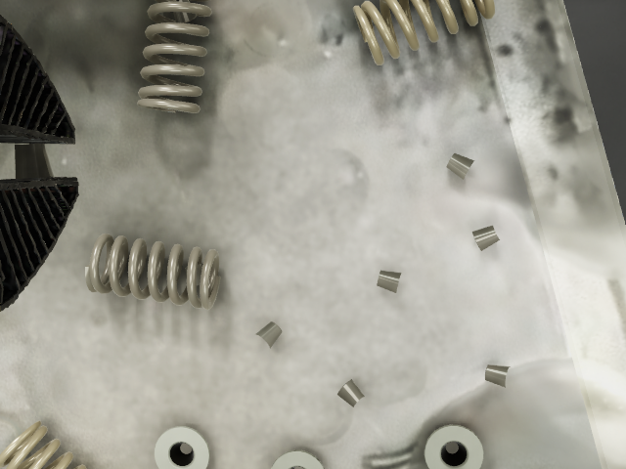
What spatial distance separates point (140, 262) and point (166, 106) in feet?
0.237

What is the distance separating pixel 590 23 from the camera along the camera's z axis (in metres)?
0.986

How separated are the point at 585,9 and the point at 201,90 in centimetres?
83.5

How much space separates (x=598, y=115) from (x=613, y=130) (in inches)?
1.16

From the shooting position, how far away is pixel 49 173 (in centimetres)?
18.3

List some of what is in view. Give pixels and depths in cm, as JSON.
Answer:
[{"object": "beige coil spring", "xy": [35, 430], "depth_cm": 32.2}, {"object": "grey spring retainer", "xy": [165, 444], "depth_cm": 32.3}, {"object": "valve keeper", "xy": [383, 280], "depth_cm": 31.5}]

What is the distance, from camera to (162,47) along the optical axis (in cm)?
29.2

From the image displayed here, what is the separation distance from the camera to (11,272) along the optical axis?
154 millimetres

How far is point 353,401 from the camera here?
0.319 metres

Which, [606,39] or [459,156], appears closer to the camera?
[459,156]

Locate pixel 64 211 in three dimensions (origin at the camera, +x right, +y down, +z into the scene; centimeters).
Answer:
(-6.2, -0.6, 18.1)

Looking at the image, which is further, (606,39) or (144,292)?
(606,39)

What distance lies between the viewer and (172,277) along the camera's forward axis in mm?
299

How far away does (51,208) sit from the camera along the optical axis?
17.5cm

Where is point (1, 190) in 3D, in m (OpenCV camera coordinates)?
(-0.064, -0.009, 0.150)

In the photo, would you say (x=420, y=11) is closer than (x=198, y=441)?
Yes

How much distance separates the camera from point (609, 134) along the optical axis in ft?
3.266

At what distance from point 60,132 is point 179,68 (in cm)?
11.5
